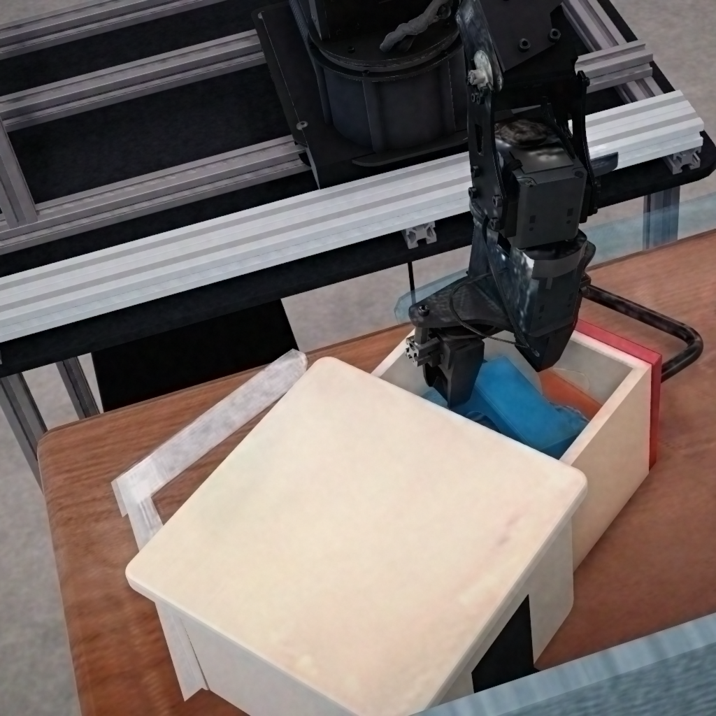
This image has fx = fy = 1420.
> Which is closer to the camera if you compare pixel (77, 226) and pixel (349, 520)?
pixel (349, 520)
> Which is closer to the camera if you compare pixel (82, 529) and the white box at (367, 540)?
the white box at (367, 540)
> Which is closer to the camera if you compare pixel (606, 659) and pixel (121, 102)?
pixel (606, 659)
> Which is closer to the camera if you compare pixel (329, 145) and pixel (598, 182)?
pixel (598, 182)
